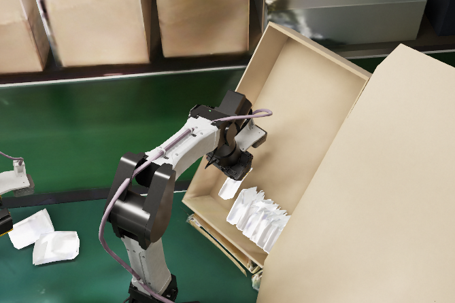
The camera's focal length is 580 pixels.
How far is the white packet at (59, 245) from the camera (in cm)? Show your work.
Physical span: about 10.2 cm
Endpoints: (33, 250), (79, 242)
Span in the image = sqrt((79 - 33)^2 + (250 - 242)^2) = 47 px
Distance from the camera = focal length * physical span / span in the image = 580 * 10.2 / 47 = 125.9 cm
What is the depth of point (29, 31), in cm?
164.6
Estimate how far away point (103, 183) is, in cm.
148.6
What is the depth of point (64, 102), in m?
1.675
